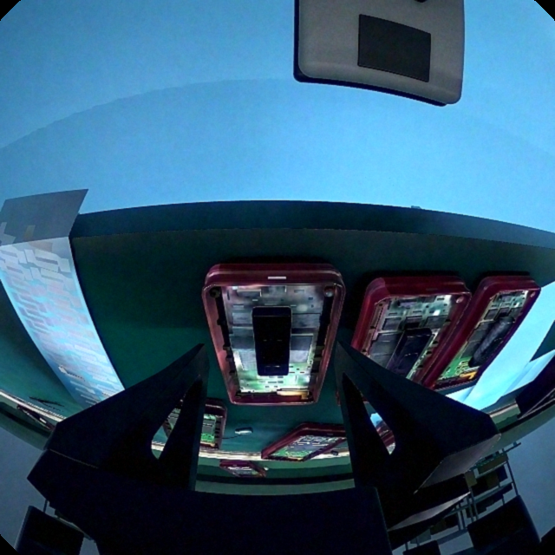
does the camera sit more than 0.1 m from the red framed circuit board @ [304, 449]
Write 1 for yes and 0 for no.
1
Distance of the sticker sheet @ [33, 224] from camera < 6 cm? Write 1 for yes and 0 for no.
0
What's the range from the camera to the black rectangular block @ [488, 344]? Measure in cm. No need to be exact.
12 cm
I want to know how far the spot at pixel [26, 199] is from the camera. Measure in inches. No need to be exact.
4 in
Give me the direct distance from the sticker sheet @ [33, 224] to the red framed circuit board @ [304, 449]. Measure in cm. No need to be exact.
31 cm
